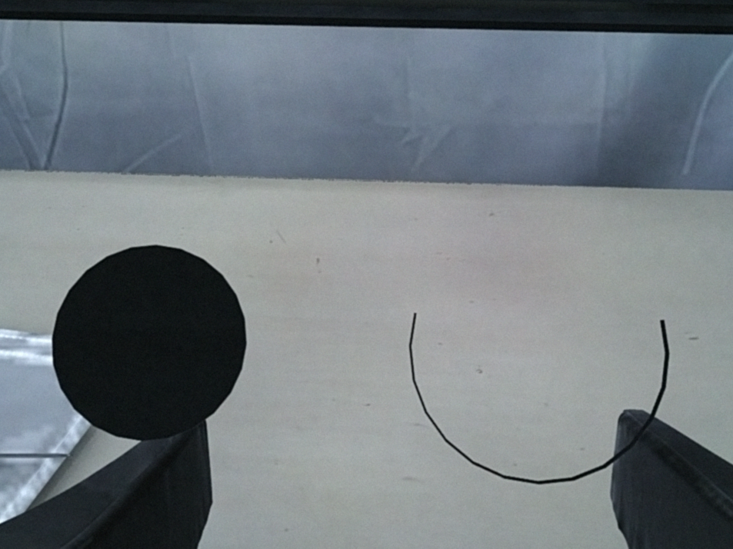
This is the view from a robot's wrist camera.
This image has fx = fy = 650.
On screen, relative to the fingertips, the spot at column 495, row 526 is lower.
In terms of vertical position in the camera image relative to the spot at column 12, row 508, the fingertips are further up.
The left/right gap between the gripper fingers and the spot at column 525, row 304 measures 10.2 centimeters to the right.
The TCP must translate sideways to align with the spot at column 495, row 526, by 4.9 centimeters to the right.
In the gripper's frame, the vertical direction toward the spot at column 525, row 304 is down.
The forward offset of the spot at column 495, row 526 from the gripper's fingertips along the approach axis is 15.5 centimeters.
